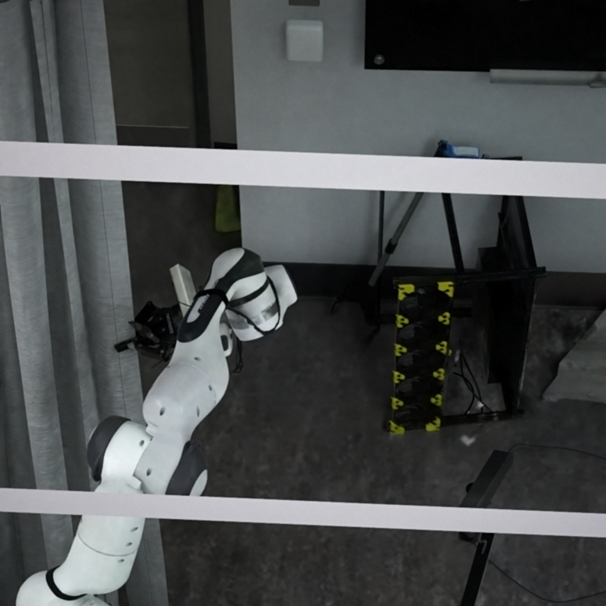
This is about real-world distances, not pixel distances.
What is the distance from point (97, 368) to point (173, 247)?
69.51 inches

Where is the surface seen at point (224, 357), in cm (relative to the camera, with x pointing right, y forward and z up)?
(-13.9, 405.9, -9.6)

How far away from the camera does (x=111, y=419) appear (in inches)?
156.96

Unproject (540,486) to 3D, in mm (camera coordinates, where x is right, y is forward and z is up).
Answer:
(598, 5763, -461)

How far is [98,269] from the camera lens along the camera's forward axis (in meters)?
4.129

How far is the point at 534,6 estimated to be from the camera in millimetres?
5068

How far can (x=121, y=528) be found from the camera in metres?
3.912

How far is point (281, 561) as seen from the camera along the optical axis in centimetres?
564.2

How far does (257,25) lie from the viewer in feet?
17.150

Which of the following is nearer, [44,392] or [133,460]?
[133,460]

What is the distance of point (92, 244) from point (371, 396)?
6.421 feet

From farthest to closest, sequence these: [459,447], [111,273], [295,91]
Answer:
1. [459,447]
2. [295,91]
3. [111,273]

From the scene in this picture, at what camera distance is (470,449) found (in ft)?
19.109

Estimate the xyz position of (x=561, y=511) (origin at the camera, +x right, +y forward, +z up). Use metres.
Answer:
(0.647, 5.722, -0.520)

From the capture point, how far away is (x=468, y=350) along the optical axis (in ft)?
19.670

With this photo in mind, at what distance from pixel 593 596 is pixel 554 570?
0.379 feet

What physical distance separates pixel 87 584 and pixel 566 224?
2.204 meters

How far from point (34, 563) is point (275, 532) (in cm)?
87.0

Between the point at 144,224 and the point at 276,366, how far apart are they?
587mm

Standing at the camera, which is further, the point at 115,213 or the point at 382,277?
the point at 382,277

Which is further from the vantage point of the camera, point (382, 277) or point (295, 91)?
point (382, 277)

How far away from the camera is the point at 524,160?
5573mm

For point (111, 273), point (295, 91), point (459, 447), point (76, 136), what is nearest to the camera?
point (76, 136)
